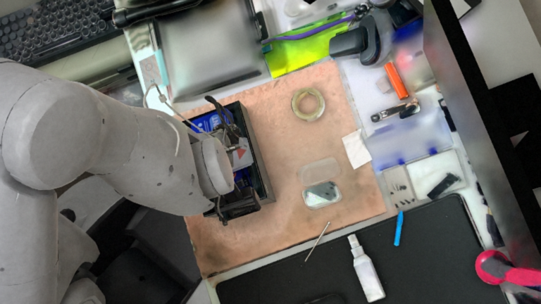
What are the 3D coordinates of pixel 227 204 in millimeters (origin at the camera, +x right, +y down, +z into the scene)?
(-67, 81, 1072)

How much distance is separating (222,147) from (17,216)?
351mm

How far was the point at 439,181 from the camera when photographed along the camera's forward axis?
116.0 centimetres

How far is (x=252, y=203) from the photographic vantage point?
1.071 metres

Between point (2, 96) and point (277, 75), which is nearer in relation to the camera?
point (2, 96)

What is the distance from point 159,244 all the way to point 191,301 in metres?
0.226

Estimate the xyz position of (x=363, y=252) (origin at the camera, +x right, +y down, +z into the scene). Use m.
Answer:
(0.153, 0.166, 1.152)

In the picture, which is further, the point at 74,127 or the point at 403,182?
the point at 403,182

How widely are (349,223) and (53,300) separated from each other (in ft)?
1.992

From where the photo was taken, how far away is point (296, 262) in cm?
119.2

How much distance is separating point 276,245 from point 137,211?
689 millimetres

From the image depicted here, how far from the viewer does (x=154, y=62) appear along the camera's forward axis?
4.285 ft

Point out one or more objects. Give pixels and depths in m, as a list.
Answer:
- clear plastic container (315, 170): 1.207 m
- white box (449, 160): 1.162 m
- small zip bag (355, 148): 1.199 m
- tan-pink mat (291, 134): 1.228 m

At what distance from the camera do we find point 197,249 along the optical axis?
1.232 meters

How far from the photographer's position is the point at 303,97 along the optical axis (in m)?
1.233

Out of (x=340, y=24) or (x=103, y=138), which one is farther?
(x=340, y=24)

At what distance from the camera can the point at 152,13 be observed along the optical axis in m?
1.296

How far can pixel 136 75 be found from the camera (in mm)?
1561
